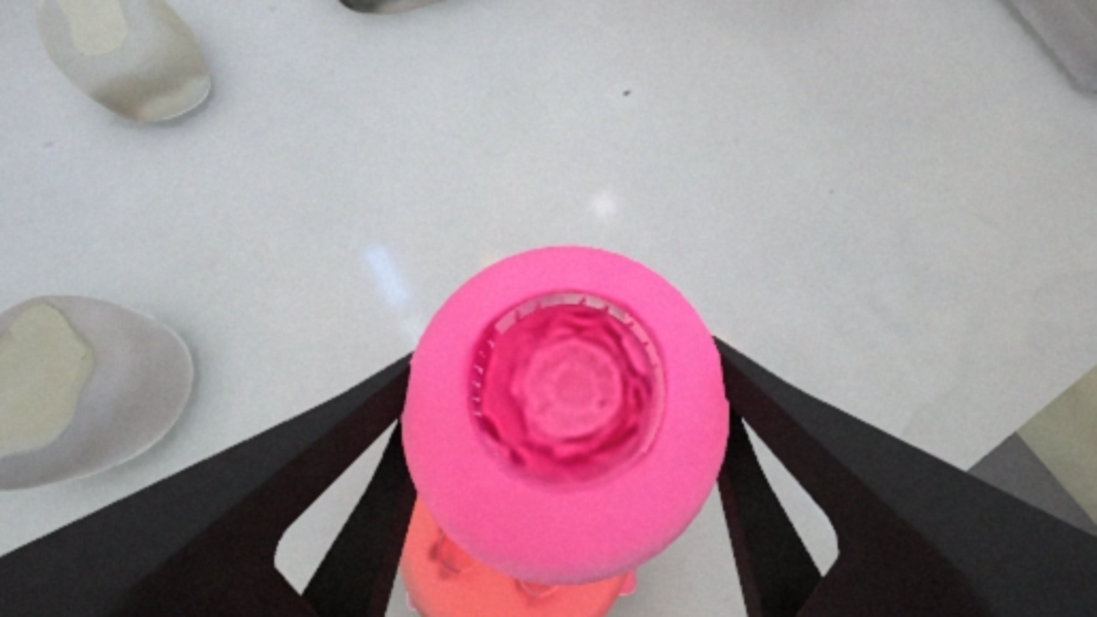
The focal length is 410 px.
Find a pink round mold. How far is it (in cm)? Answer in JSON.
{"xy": [532, 354], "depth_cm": 10.6}
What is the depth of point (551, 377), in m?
0.104
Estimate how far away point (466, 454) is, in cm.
9.0
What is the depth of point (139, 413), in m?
0.149
